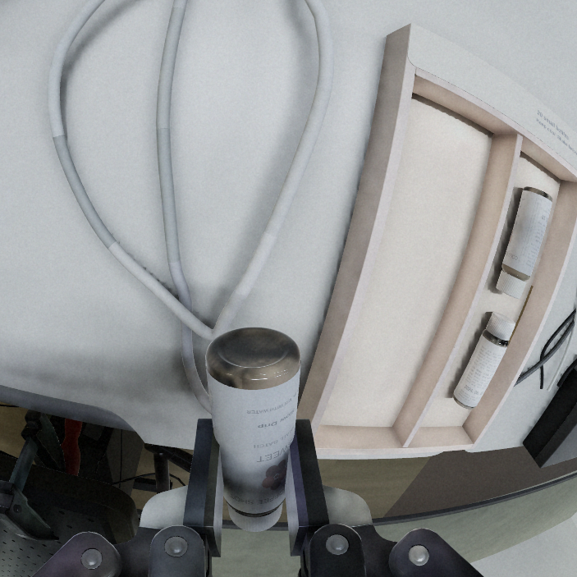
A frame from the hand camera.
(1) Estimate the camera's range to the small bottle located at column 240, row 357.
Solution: The camera is 3.0 inches from the small bottle located at column 240, row 357.
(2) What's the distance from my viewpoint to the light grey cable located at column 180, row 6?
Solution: Close to 4.9 inches.
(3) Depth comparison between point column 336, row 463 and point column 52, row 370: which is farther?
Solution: Looks like point column 336, row 463.
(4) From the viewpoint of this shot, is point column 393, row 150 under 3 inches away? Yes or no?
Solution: no
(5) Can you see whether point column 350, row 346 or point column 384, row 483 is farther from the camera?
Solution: Point column 384, row 483 lies farther out.
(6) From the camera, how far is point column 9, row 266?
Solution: Roughly 6.5 inches.
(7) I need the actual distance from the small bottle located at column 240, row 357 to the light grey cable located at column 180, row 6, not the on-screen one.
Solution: Around 7.0 inches, point to point.
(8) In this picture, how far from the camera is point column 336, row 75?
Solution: The depth is 6.3 inches.
